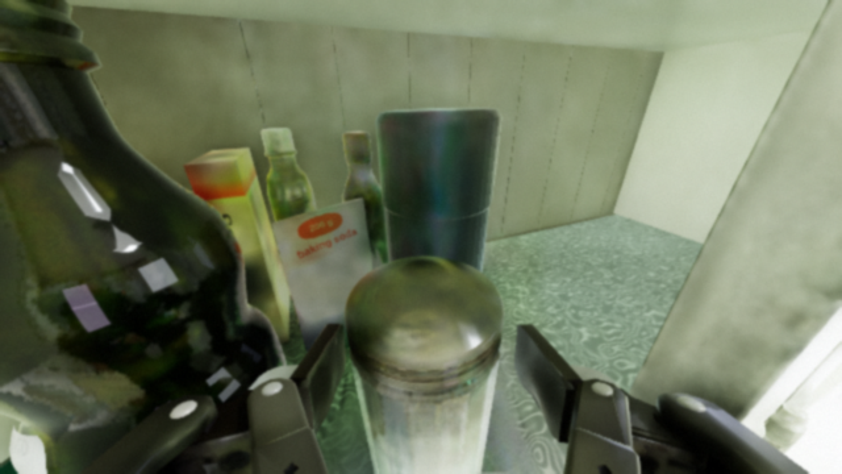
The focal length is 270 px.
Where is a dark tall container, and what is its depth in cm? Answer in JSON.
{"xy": [446, 213], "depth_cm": 17.7}
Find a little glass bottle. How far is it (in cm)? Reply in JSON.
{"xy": [288, 192], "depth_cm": 24.5}
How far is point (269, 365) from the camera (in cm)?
9.9
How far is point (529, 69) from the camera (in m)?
0.361
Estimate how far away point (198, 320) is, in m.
0.072
